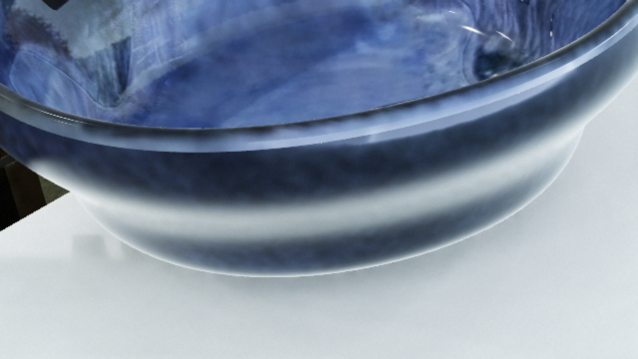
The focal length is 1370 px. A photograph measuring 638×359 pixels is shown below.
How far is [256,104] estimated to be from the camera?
1.348 ft

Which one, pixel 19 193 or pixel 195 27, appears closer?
pixel 195 27

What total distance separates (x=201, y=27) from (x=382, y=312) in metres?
0.13

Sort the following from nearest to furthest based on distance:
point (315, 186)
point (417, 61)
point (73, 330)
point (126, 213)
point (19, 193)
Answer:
point (315, 186), point (126, 213), point (73, 330), point (417, 61), point (19, 193)

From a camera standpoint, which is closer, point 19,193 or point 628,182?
point 628,182

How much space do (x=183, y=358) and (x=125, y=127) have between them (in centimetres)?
7.2

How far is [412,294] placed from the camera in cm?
34.2

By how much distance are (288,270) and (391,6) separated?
0.14 meters

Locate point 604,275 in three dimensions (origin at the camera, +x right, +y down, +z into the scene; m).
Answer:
(0.071, 0.024, 0.339)

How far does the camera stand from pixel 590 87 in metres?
0.30

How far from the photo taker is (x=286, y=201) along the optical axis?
11.29 inches

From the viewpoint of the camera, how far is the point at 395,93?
40.4 cm

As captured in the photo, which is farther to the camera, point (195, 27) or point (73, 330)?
point (195, 27)

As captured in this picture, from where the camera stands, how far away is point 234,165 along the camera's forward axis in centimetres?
28.0

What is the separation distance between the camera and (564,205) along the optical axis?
36.5 centimetres

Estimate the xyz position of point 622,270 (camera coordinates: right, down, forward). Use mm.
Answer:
(75, 23, 340)

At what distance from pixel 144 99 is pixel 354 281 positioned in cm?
10.1

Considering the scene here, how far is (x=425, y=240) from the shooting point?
1.056ft

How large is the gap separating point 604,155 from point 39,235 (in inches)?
6.26

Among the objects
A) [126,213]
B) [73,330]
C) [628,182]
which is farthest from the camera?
[628,182]

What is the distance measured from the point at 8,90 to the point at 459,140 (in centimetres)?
10.2

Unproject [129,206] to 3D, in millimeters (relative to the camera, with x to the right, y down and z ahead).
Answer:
(-42, 6, 303)

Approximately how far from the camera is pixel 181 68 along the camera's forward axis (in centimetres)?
42.4
